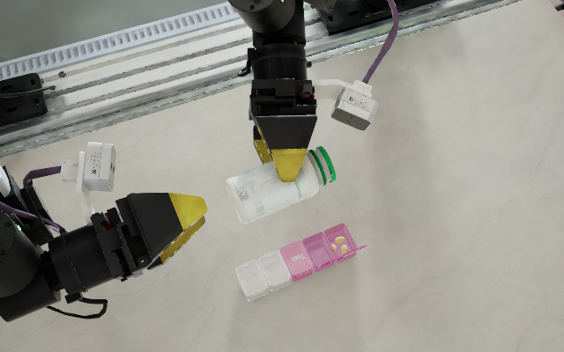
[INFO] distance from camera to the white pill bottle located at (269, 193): 0.64 m
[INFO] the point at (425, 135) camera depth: 0.87 m
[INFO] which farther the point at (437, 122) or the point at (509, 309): the point at (437, 122)
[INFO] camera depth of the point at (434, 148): 0.86 m
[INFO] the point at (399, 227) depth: 0.80 m
